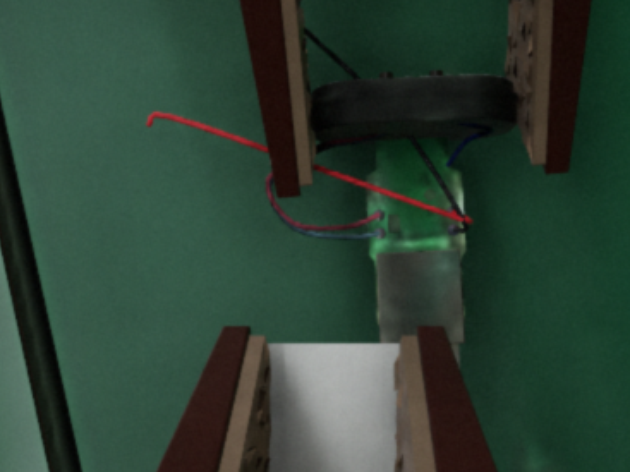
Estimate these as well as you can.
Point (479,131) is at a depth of 0.198 m.
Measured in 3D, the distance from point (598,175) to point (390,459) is 0.095 m.
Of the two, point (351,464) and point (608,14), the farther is point (608,14).
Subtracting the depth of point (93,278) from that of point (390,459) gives -0.077 m.
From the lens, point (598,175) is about 0.231 m away.
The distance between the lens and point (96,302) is 0.233 m.
